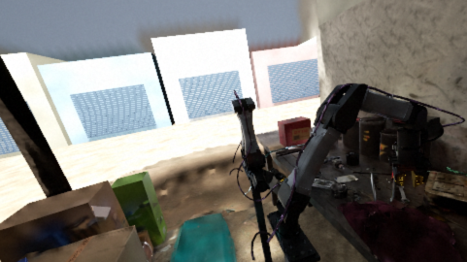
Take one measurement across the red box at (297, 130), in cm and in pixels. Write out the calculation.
Physical span ≈ 22.5 cm
Endpoints: (278, 133), (311, 129)
Apparent span = √((311 - 278)² + (133 - 129)²) = 33 px
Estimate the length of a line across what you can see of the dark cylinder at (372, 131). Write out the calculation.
Physical span ≈ 21.9 cm
Endpoints: (372, 116), (372, 156)
Apparent span = 156 - 116 = 40 px
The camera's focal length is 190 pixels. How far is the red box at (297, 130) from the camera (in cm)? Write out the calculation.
Distance = focal length × physical span / apparent span = 190 × 22.5 / 33 = 129.5 cm
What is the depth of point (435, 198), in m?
0.564
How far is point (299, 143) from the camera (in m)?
1.295
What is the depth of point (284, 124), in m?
1.237
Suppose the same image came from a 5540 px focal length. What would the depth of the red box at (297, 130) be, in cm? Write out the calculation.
Distance = focal length × physical span / apparent span = 5540 × 22.5 / 33 = 3777.3 cm
